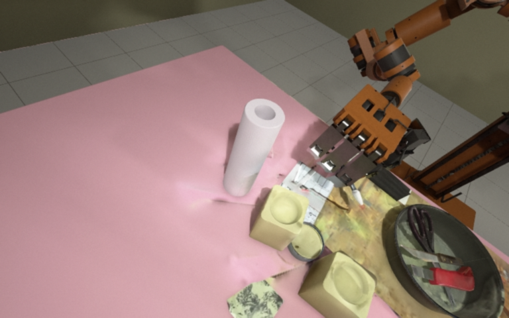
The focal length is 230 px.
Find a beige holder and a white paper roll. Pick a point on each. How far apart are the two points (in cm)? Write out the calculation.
Beige holder: pixel (329, 285), depth ≈ 36.2 cm
White paper roll: pixel (270, 120), depth ≈ 36.9 cm
Offset in the image plane ≈ 27.7 cm
Depth offset = 36.9 - 36.2 = 0.7 cm
Straight-line distance = sqrt(offset in the image plane^2 + depth offset^2) = sqrt(27.7^2 + 0.7^2) = 27.7 cm
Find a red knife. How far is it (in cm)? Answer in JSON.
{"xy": [465, 274], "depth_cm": 51.9}
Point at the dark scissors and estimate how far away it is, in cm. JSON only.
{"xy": [425, 239], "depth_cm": 50.7}
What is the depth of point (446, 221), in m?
0.553
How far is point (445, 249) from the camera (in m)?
0.554
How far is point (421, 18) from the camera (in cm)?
67.8
